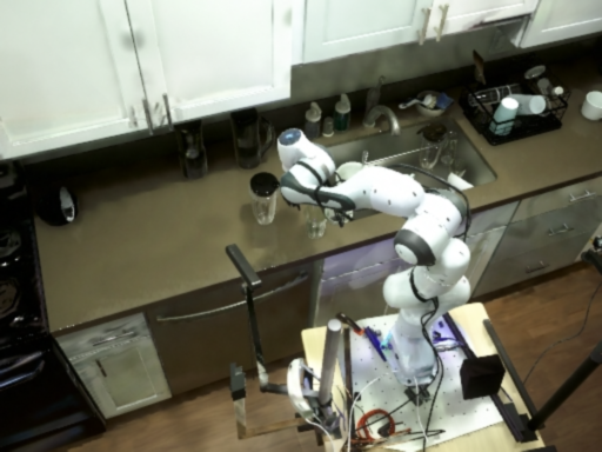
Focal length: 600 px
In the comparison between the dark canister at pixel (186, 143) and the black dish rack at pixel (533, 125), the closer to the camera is the dark canister.
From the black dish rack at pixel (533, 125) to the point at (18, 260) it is 2.03m.
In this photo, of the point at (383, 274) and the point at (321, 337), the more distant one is the point at (383, 274).
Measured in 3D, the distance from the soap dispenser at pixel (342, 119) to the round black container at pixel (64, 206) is 1.11m.
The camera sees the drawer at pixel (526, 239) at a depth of 2.64m.
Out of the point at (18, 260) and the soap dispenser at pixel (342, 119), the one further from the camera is the soap dispenser at pixel (342, 119).
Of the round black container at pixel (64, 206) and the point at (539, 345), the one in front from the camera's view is the round black container at pixel (64, 206).
